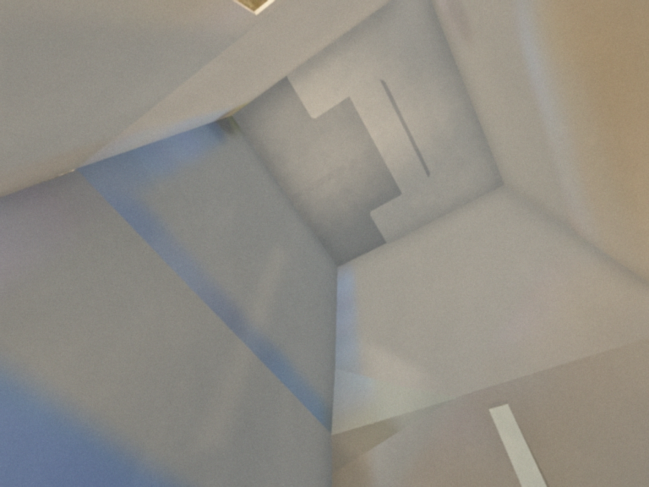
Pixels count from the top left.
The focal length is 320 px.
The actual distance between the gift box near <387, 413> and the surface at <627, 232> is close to 0.082 m.
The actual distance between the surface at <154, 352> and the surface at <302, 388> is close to 0.053 m.
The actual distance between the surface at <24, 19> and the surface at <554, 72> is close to 0.101 m.
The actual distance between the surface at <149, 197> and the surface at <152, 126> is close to 0.017 m.
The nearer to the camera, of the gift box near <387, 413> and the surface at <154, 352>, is the surface at <154, 352>.
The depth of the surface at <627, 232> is 0.085 m.
